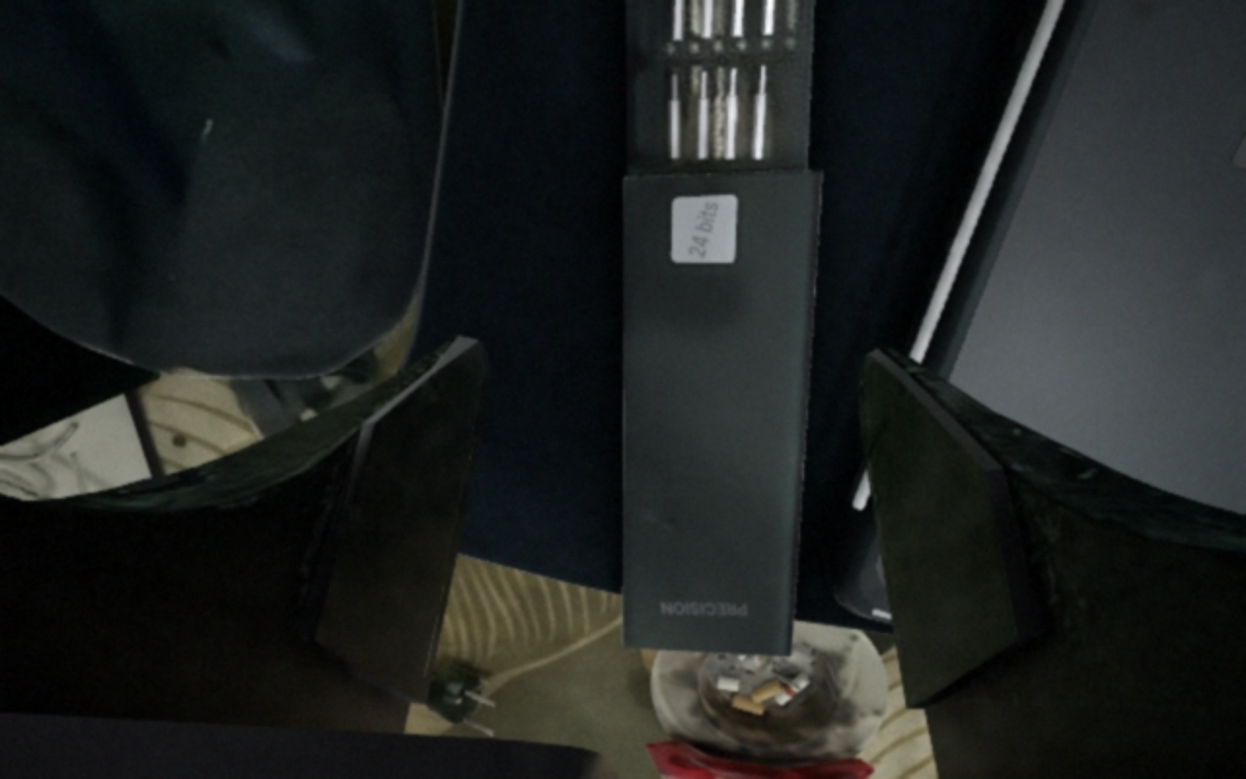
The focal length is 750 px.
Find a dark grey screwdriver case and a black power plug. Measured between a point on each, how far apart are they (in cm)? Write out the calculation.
Dark grey screwdriver case: pixel (732, 250), depth ≈ 21.3 cm
Black power plug: pixel (444, 694), depth ≈ 50.5 cm
Offset in the image plane ≈ 28.8 cm
Depth offset = 50.5 - 21.3 = 29.2 cm
Straight-line distance = √(offset in the image plane² + depth offset²) = √(28.8² + 29.2²) = 41.0 cm
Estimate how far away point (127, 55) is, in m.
0.34
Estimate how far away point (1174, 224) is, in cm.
18.6
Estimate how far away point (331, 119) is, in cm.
35.7
